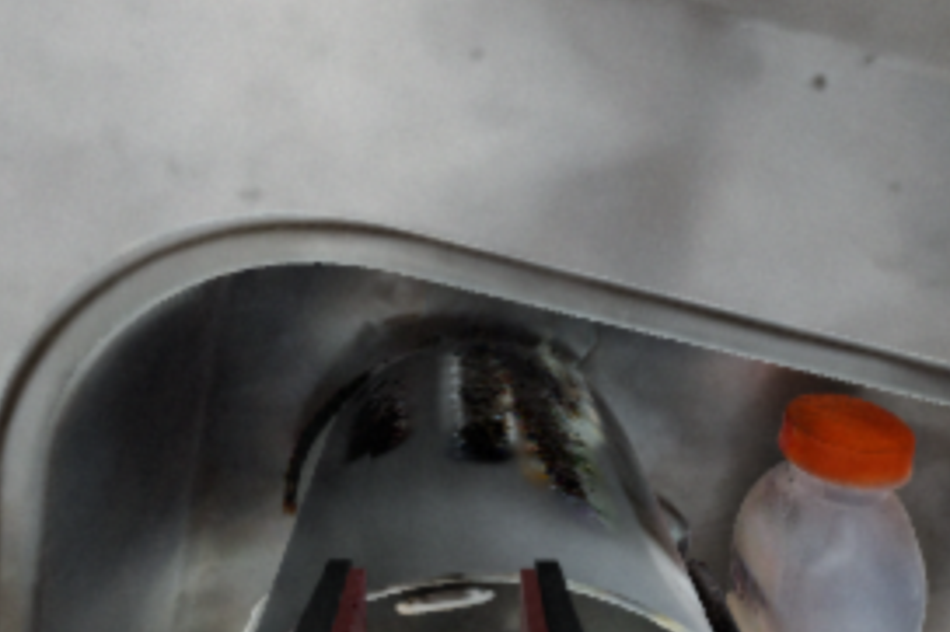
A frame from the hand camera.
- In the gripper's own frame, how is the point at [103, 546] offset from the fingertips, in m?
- left: 0.105 meters / down: 0.025 meters / forward: 0.069 meters
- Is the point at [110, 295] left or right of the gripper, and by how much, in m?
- left: 0.071 meters
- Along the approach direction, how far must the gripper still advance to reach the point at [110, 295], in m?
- approximately 0.019 meters
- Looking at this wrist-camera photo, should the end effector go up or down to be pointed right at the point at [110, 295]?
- up
